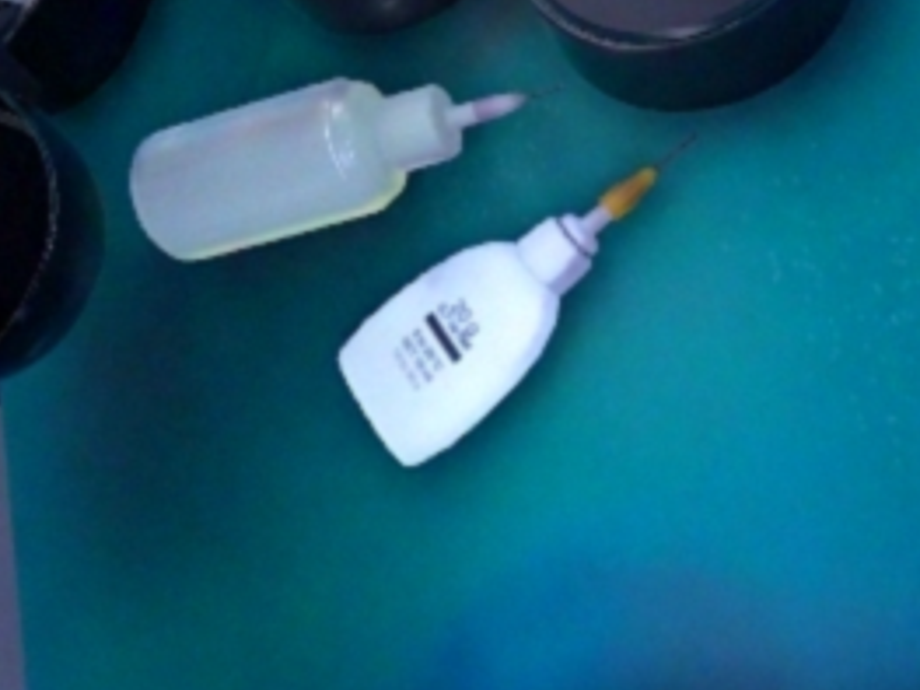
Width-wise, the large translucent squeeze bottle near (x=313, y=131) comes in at 1.6in.
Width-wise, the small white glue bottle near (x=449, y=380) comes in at 1.7in.
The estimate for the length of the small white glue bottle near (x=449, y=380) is 2.4in.
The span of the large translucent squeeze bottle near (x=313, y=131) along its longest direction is 2.9in.
